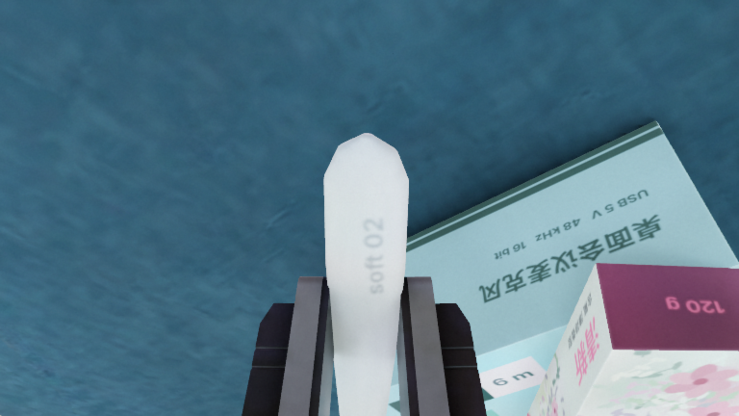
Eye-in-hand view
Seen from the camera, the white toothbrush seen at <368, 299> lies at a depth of 4in.
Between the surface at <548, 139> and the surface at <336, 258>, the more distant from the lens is the surface at <548, 139>.
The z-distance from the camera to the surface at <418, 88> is 10in.
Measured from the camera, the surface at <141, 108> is 10in away.
